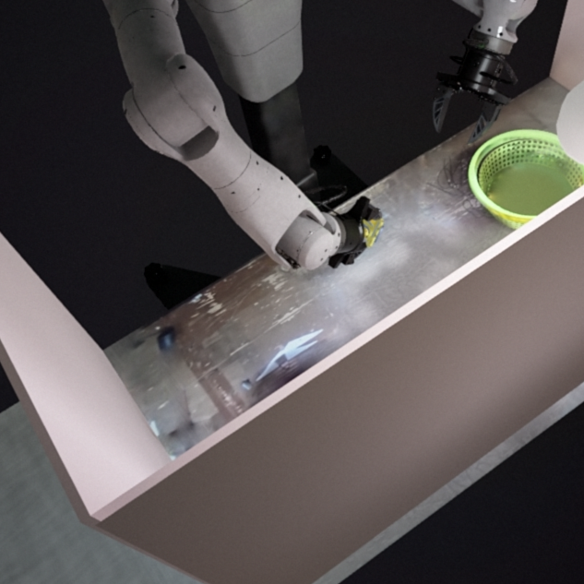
The depth of the green basket @ (511, 192) is 1.41 meters.
The point at (208, 34) has a depth from the camera of 1.28 meters.
In terms of distance to the camera, between the point at (297, 131) and the point at (160, 65) the larger belongs to the point at (297, 131).
The distance between the lens and the point at (198, 10) is 1.21 meters.
